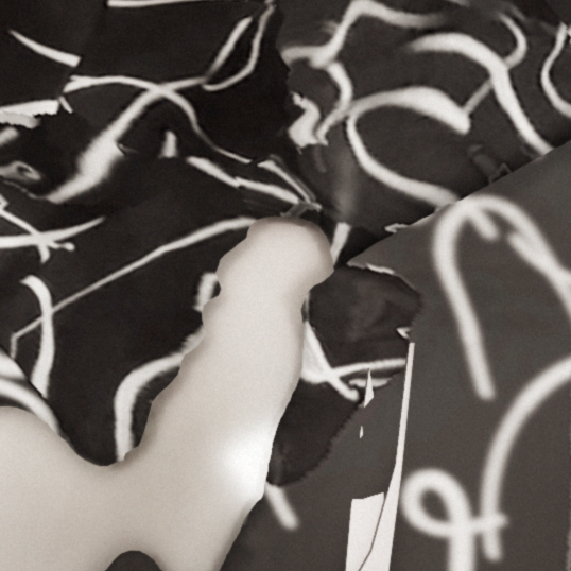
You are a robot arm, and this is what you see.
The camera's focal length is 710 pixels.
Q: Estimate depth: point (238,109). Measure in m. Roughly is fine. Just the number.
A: 0.23
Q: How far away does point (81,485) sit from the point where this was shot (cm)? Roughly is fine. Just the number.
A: 21
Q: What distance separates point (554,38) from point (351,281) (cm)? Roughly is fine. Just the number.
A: 13
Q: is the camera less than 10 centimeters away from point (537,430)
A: Nope.
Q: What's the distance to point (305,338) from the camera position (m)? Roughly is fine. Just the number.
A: 0.22
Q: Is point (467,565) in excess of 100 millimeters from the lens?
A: Yep.
